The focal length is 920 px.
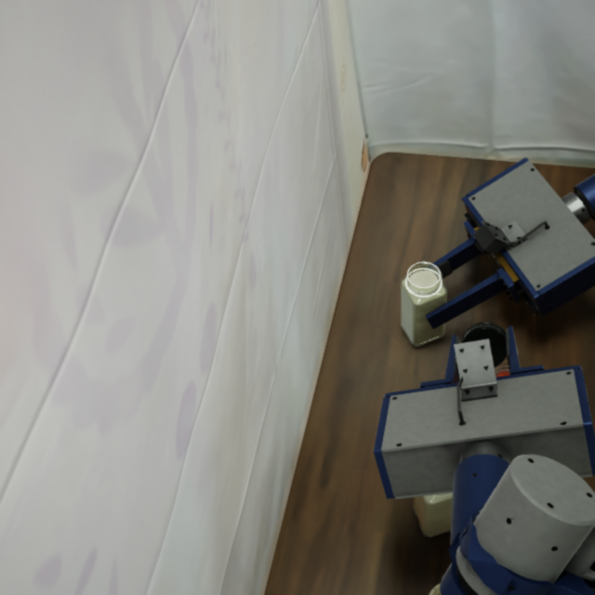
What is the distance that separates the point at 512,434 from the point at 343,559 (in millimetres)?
317

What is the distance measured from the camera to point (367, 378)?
1012 mm

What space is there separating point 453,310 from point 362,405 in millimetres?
141

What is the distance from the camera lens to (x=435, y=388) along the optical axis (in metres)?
0.73

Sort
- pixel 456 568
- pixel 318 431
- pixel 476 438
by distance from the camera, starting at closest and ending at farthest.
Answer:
pixel 456 568, pixel 476 438, pixel 318 431

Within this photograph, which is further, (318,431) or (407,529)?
(318,431)

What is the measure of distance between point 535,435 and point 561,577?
13.8 centimetres

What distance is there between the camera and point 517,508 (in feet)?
1.60

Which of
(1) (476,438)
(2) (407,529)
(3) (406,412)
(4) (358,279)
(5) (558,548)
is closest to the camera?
(5) (558,548)

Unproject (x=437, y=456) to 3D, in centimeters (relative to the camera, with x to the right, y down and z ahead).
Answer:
(10.0, 11.4, 66.2)

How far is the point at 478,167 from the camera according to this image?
1.18 meters

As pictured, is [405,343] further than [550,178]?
No

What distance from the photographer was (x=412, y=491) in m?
0.68

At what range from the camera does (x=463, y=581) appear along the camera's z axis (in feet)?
1.73

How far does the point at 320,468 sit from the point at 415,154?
18.02 inches

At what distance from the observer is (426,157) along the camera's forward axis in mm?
1199

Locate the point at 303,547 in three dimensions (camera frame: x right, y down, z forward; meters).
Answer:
(0.006, 0.245, 0.907)

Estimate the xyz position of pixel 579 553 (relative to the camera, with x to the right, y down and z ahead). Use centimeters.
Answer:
(15.5, 14.1, 50.7)

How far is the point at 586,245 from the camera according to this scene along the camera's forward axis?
928mm

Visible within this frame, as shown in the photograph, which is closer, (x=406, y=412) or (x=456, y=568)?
(x=456, y=568)

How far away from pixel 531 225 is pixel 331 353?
25.8cm

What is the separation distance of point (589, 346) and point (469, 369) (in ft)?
1.15

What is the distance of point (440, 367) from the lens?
101.2cm
